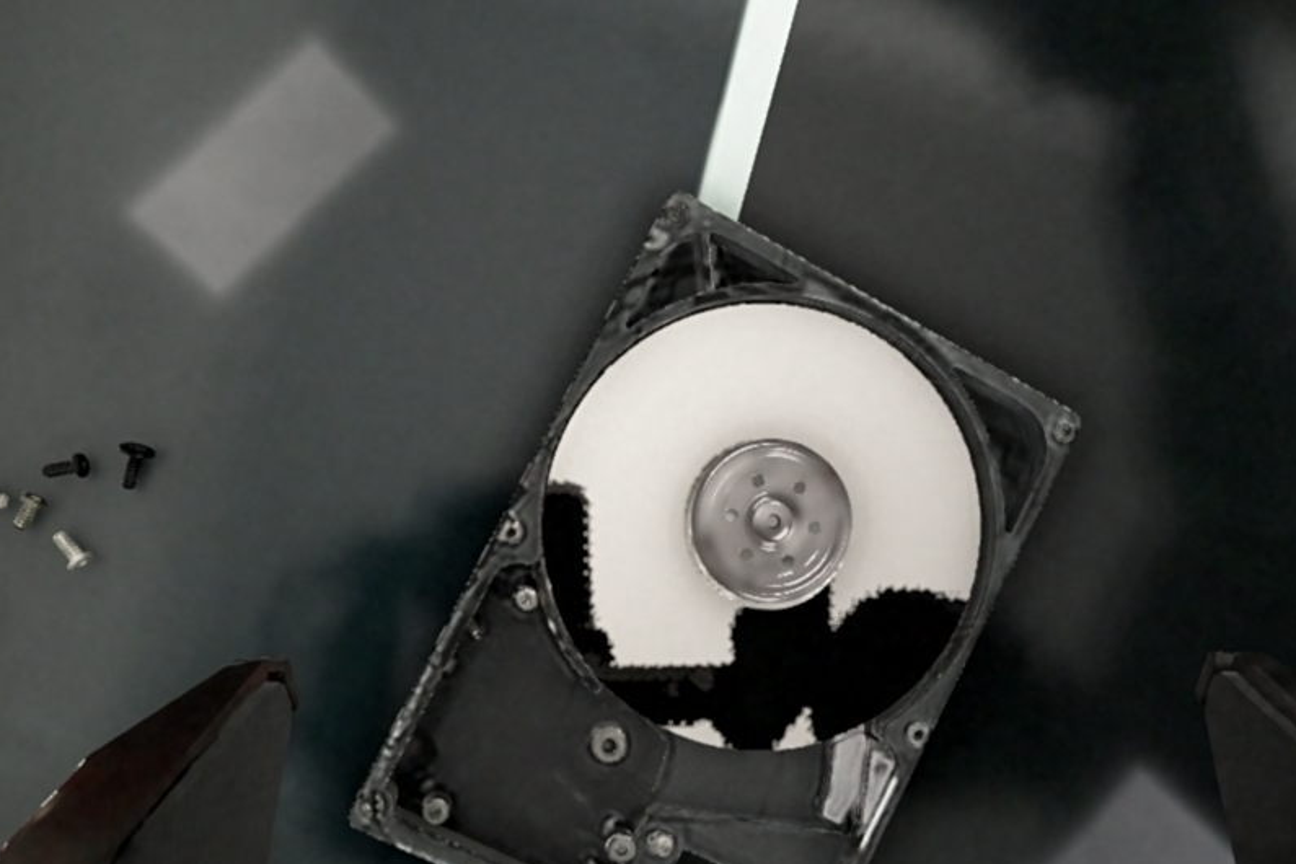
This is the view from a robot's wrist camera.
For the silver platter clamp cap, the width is 0.9 in.
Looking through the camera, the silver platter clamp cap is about 6.9 in away.
